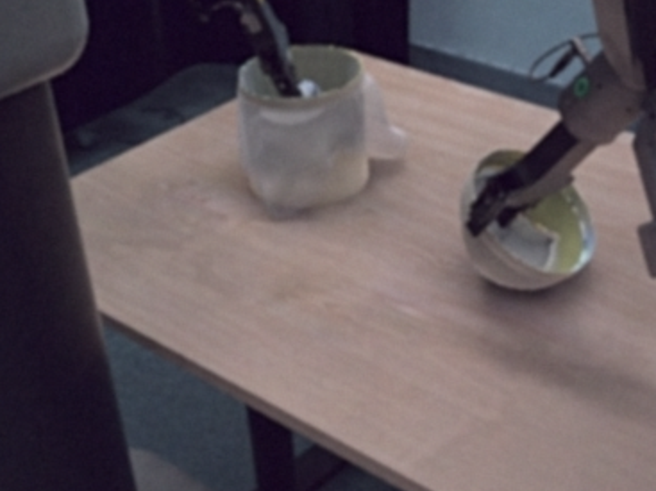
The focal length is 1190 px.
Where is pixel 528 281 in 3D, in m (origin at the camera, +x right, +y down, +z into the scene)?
(0.180, 0.032, 1.065)

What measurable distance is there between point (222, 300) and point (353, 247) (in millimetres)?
149

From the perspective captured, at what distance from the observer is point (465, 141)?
1376 mm

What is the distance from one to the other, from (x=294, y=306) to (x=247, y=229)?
0.15 meters

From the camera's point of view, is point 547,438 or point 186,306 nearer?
point 547,438

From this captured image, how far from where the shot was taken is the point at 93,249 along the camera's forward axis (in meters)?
1.23

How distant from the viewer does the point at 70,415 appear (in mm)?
1002

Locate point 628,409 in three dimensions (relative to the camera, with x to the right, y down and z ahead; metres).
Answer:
(0.243, 0.133, 0.955)

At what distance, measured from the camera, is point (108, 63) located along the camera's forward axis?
2.47 m

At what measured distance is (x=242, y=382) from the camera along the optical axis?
102.3cm

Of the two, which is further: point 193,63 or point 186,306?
point 193,63

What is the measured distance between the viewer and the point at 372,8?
268.4 centimetres

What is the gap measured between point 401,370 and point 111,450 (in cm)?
26.7

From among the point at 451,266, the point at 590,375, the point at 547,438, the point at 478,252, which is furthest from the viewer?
the point at 451,266

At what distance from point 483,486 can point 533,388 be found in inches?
4.96

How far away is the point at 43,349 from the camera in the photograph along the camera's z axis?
0.96 metres

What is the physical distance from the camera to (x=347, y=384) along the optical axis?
39.75 inches

